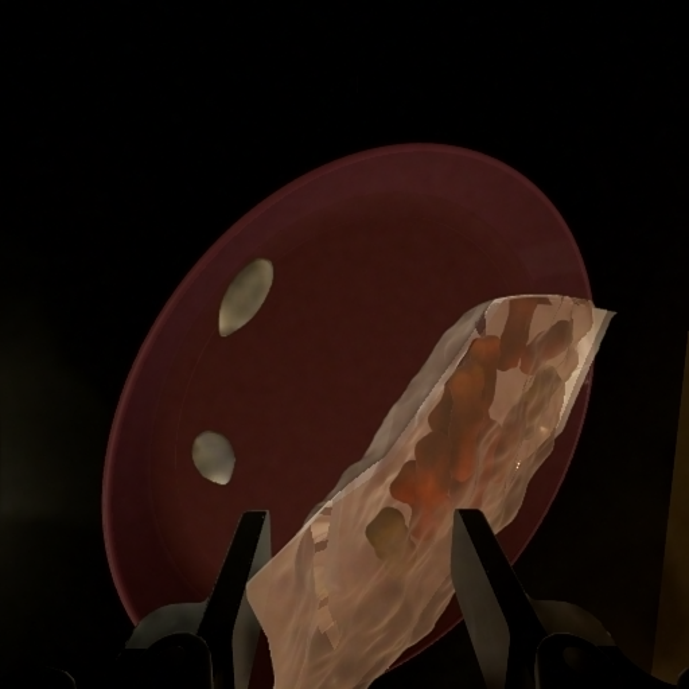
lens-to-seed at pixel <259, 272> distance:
11 cm.
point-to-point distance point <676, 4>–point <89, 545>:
30 cm.
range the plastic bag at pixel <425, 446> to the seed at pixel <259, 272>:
6 cm.
